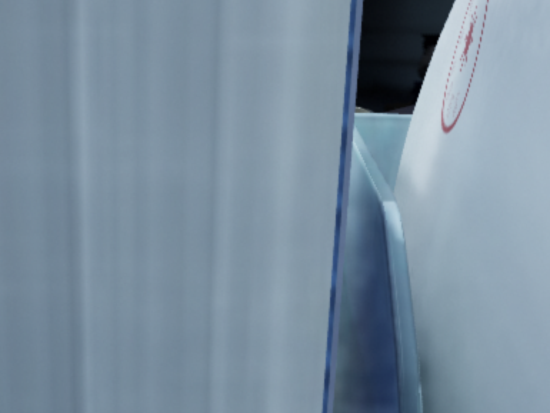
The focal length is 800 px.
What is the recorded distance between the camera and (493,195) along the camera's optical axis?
0.414 ft

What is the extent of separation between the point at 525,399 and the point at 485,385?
15mm

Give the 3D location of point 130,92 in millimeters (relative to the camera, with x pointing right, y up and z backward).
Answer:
(-5, 4, -29)

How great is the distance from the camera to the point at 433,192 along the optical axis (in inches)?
7.11

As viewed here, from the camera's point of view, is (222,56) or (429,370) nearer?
(222,56)

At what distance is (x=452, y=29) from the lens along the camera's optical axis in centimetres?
21.6

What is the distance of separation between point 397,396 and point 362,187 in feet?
0.226

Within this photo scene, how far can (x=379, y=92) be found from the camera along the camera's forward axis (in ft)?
1.866

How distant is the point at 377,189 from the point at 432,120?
0.054 meters

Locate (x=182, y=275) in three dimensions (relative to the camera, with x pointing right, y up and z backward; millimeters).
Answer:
(-4, -3, -31)

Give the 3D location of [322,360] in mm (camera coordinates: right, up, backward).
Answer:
(2, -6, -32)

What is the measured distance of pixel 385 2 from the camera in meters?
0.556

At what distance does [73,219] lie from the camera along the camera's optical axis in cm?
3.0

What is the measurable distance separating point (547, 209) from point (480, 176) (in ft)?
0.096

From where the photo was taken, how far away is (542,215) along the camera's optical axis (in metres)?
0.107

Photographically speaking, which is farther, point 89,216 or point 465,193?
point 465,193

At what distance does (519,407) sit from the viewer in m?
0.107

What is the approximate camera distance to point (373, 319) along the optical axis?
156 millimetres
